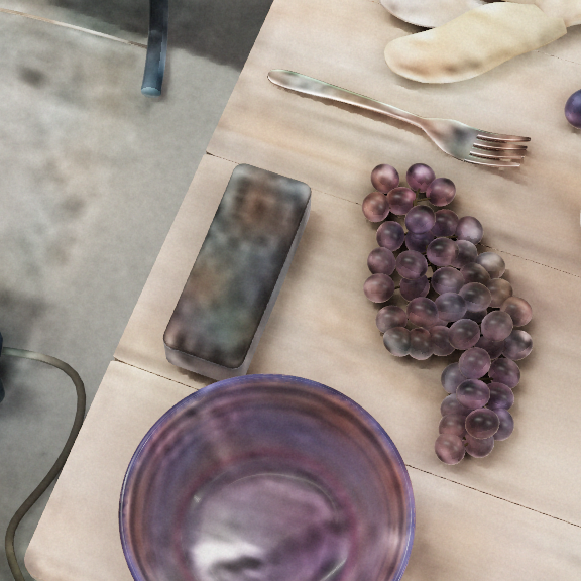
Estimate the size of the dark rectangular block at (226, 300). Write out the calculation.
Actual size ≈ 13.5 cm
Edge pixels: (197, 373), (278, 174)
Size in the image = √((278 - 197)² + (373 - 174)²) = 215 px
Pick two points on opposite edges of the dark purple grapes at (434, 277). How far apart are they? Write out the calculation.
Actual size ≈ 19.1 cm
Edge pixels: (380, 164), (510, 436)
Size in the image = √((510 - 380)² + (436 - 164)²) = 301 px
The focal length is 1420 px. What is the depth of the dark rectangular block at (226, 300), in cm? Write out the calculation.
Distance from the camera = focal length · actual size / size in the image = 1420 · 13.5 / 215 = 89.2 cm
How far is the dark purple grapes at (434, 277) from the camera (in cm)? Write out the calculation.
Distance from the camera = focal length · actual size / size in the image = 1420 · 19.1 / 301 = 90.1 cm
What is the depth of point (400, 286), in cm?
87.1
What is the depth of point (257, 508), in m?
0.826
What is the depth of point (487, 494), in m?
0.828
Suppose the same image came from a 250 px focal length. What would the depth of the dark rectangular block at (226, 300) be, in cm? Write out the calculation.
Distance from the camera = focal length · actual size / size in the image = 250 · 13.5 / 215 = 15.7 cm
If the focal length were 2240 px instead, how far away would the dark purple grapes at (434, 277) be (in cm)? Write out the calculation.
Distance from the camera = focal length · actual size / size in the image = 2240 · 19.1 / 301 = 142.1 cm
